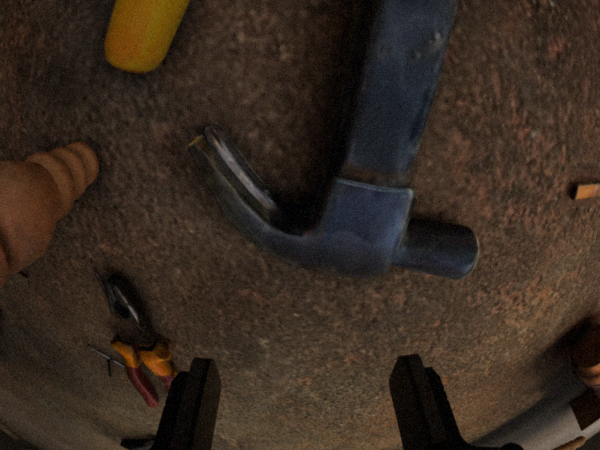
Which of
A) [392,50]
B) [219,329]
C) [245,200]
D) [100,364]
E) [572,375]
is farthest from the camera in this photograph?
[572,375]

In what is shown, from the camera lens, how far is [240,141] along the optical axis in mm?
123

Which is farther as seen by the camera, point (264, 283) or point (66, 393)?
point (66, 393)

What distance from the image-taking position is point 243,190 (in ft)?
0.349

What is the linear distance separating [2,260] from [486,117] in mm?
198

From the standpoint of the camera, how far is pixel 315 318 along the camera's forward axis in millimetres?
179

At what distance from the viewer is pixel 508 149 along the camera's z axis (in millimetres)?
121

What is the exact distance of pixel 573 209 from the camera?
0.138 meters

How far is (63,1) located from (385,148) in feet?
0.536

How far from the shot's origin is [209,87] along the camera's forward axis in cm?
11.0

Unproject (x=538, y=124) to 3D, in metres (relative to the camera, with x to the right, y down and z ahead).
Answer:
(0.122, -0.051, 0.113)

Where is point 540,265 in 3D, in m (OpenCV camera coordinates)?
(0.168, 0.029, 0.161)

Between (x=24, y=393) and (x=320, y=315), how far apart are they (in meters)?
0.706

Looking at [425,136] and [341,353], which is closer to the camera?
[425,136]

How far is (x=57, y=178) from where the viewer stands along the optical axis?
9.2 cm

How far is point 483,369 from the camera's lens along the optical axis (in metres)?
0.225

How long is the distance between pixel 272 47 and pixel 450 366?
0.264 m

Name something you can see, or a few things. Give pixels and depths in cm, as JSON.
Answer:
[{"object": "small wood chip", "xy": [590, 191], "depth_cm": 12.5}, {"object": "small turned wooden post", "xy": [22, 209], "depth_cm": 6.9}]
